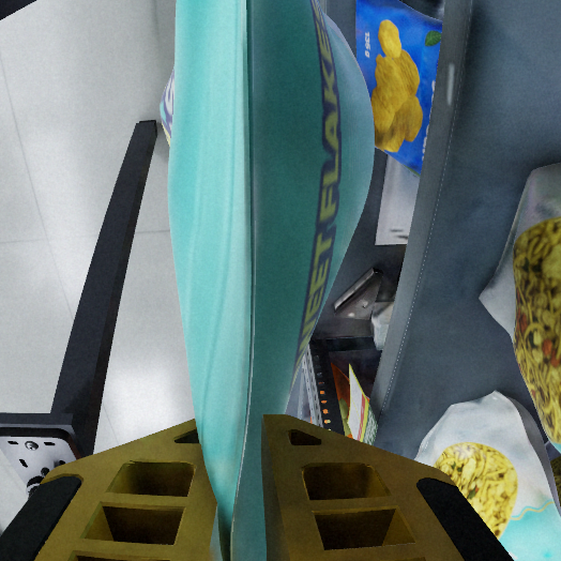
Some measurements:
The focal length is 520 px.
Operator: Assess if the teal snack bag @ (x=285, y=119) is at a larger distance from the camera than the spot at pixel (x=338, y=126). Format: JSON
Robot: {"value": false}
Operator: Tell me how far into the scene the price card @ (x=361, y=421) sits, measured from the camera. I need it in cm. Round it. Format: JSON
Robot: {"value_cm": 50}
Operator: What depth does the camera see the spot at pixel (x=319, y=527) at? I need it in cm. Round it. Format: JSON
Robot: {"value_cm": 6}
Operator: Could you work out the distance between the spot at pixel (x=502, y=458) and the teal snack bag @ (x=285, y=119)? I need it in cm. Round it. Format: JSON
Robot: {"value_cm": 41}
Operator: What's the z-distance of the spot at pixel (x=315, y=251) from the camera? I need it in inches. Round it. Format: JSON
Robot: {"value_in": 4}
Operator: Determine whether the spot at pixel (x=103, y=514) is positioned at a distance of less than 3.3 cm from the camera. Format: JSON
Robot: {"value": false}
